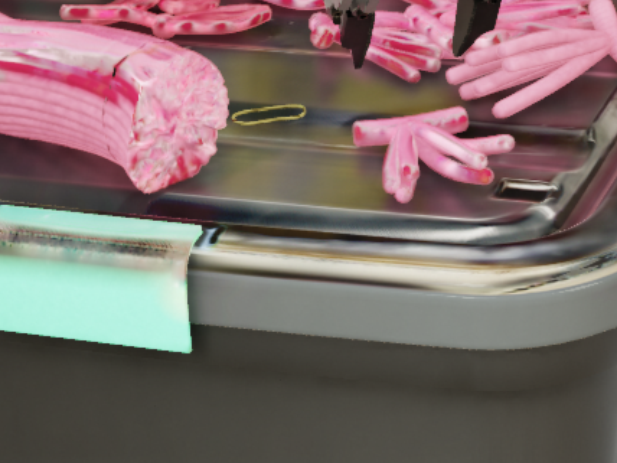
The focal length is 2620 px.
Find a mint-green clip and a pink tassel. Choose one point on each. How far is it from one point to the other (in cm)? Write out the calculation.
Mint-green clip: pixel (58, 256), depth ≈ 119.8 cm
Pink tassel: pixel (427, 127), depth ≈ 125.8 cm
Gap across the image ≈ 18.1 cm
Depth gap = 125.8 − 119.8 = 6.0 cm
Total distance = √(gap across the image² + depth gap²) = √(18.1² + 6.0²) = 19.1 cm
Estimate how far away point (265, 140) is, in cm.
131.2
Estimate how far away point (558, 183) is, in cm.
123.5
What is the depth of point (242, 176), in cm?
126.2
